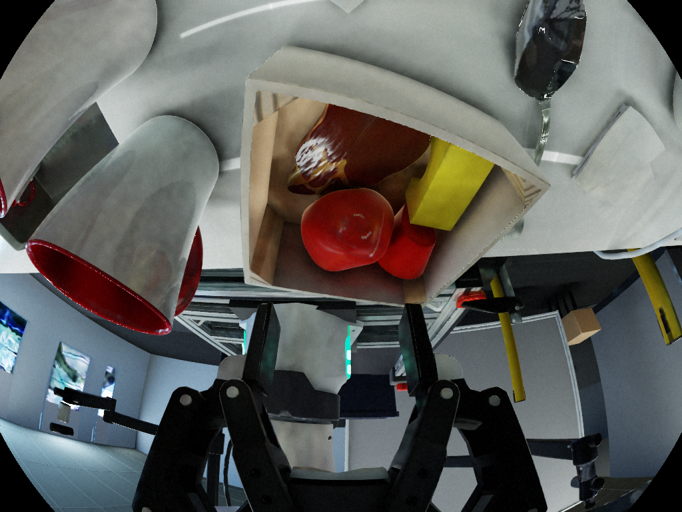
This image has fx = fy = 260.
<question>Would you say the metal spoon located at (547, 59) is left or right of the gripper?
1. left 2. right</question>
<answer>2</answer>
<question>how far sideways is the white napkin located at (621, 152) from the tool tip
1. right 22.4 centimetres 2. left 22.4 centimetres</question>
<answer>1</answer>
<question>How far away along the pointing direction is the white cable located at (612, 256) from the gripper fingertips?
1. 73.1 centimetres 2. 17.6 centimetres 3. 35.8 centimetres 4. 8.6 centimetres</question>
<answer>4</answer>
<question>Determine the left-right offset of the white cable located at (612, 256) from the fingertips.
1. right 36.0 centimetres 2. left 36.0 centimetres</question>
<answer>1</answer>
<question>What is the depth gap between the gripper fingertips and the white napkin located at (621, 152), along the approach direction only?
1. 6.3 centimetres 2. 52.1 centimetres 3. 12.8 centimetres 4. 25.8 centimetres</question>
<answer>1</answer>
<question>Is pixel (622, 197) to the gripper's left or to its right?
1. right 2. left</question>
<answer>1</answer>
